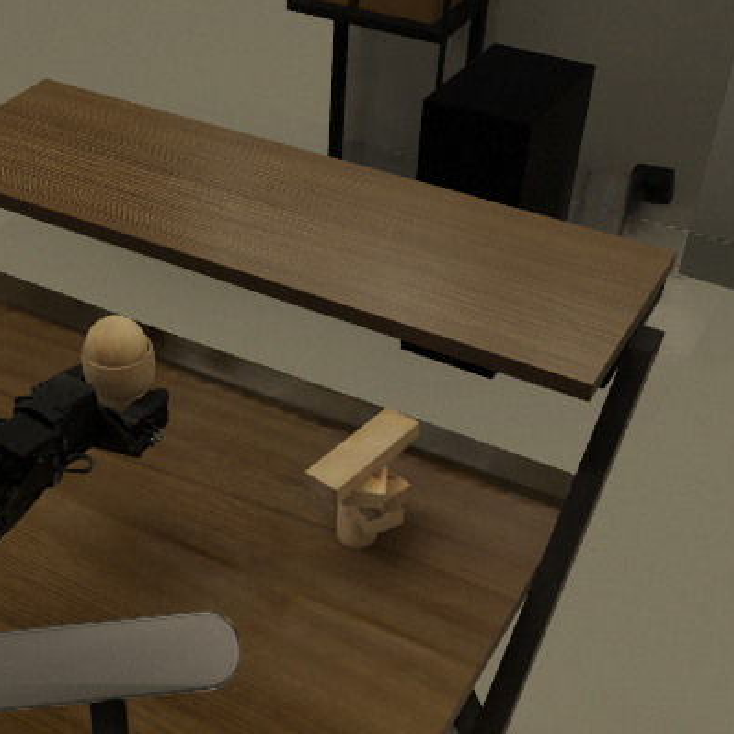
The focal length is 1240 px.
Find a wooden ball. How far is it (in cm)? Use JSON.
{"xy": [114, 335], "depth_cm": 81.5}
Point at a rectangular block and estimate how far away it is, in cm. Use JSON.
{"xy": [394, 431], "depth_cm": 88.5}
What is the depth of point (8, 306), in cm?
116.2
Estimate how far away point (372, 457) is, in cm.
86.4
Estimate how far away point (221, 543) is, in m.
0.925
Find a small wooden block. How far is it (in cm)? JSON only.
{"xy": [370, 492], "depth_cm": 85.8}
